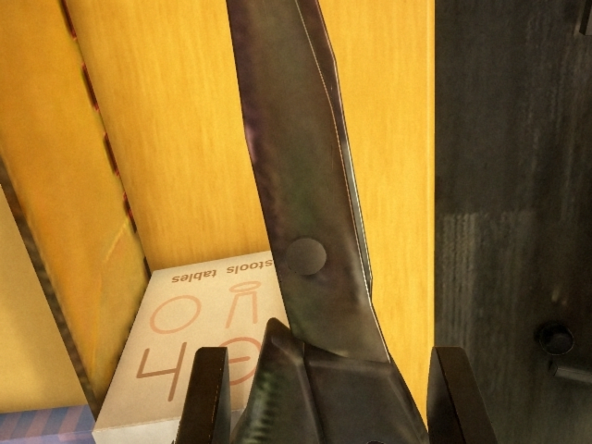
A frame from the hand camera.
What's the depth of the dark round disc at x=550, y=338 in this frame? Use feet.
4.6 ft
What's the depth of the grey bar at x=562, y=367 in this frame? Use feet.
4.8 ft
What's the depth of point x=22, y=332 in this frame? Use feet.
0.9 ft
What's the depth of point x=265, y=302 in this frame? Use feet.
0.8 ft
What's the depth of point x=501, y=400 in this frame? Use feet.
5.1 ft
What's the depth of point x=493, y=133 in this frame? Use feet.
4.1 ft
